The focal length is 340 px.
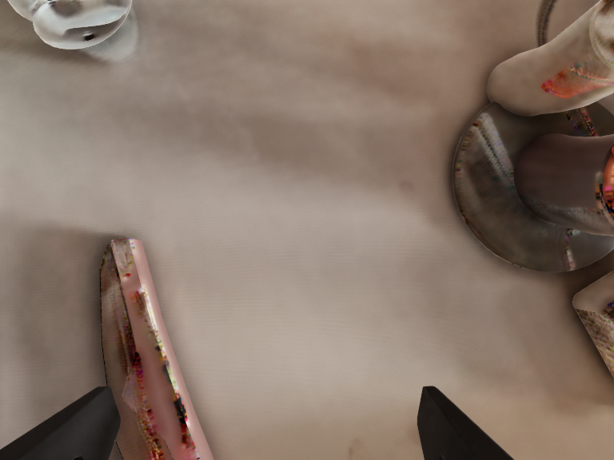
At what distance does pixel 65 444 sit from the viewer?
0.072m

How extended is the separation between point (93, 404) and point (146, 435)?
0.074m

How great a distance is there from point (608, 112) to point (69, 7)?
232mm

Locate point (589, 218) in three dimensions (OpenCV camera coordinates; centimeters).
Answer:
(10.3, -0.4, 12.4)

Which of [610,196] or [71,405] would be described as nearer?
[71,405]

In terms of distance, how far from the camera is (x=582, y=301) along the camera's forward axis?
0.491ft

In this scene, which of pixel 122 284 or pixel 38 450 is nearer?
pixel 38 450

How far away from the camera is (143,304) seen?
0.143m

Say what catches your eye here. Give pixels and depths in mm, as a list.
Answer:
- small whitish cylinder [575,54]: 114 mm

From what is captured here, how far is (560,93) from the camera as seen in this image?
126 millimetres

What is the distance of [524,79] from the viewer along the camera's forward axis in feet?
0.451

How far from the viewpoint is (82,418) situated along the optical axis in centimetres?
7.7

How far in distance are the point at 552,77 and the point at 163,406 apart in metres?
0.197

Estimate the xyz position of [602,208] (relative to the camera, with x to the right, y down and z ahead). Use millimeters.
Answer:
(102, -7, 118)

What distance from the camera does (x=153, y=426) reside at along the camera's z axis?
0.140 meters

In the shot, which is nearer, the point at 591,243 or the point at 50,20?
the point at 50,20

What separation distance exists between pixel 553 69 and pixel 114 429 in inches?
7.14

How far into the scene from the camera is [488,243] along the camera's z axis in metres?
0.153
